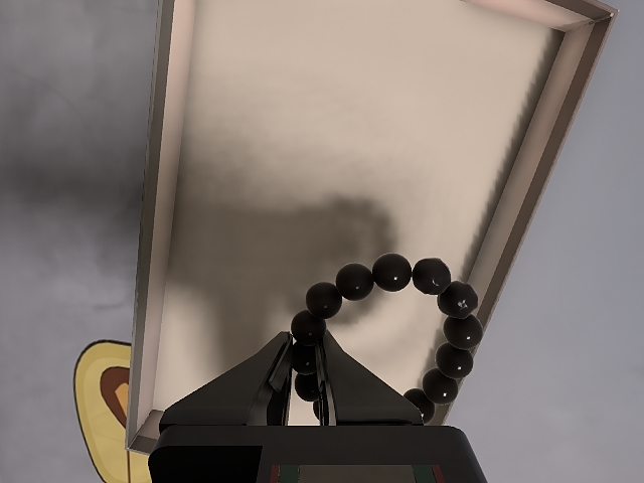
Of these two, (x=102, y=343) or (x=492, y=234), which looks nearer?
(x=492, y=234)

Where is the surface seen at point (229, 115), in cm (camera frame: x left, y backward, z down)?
(5.0, -18.6, -6.9)

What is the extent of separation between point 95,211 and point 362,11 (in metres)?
0.20

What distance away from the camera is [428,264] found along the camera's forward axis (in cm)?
13.0

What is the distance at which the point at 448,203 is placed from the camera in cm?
20.1

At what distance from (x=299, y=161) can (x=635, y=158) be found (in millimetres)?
201

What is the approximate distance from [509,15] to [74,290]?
1.012 ft

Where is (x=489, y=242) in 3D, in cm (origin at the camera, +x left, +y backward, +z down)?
(-9.9, -20.2, 0.0)

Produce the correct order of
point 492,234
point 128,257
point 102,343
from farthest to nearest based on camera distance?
point 102,343 > point 128,257 > point 492,234

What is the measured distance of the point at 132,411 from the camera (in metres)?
0.21

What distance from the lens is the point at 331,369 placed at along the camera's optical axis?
106mm

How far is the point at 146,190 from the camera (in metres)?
0.17

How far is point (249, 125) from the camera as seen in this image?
0.617 feet

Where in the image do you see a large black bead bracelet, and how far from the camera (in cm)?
[385, 272], 12.8 cm

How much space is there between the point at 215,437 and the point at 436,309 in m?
0.18

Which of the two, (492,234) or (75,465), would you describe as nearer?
(492,234)

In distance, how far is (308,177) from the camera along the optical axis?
0.20 meters

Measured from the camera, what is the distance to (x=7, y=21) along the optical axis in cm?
19.3
